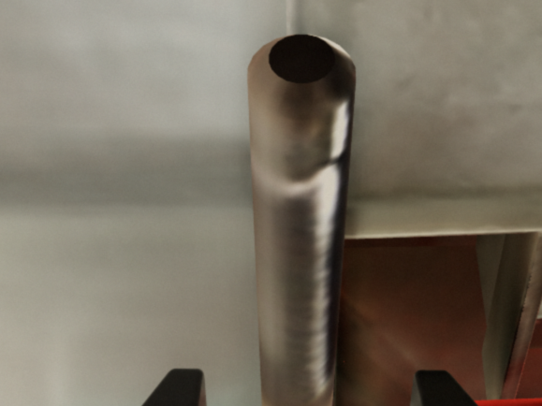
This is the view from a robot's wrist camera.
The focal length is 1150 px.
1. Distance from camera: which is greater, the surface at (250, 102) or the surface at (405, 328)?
the surface at (405, 328)
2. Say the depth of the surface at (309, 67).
10.4 cm
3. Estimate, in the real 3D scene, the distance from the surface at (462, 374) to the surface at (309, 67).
9.3 cm
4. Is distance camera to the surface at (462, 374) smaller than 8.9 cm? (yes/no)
no
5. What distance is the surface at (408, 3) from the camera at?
12.7 cm
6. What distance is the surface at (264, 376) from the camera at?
14.8 cm
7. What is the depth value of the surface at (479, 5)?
12.7 cm
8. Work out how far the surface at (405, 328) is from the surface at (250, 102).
9.1 cm
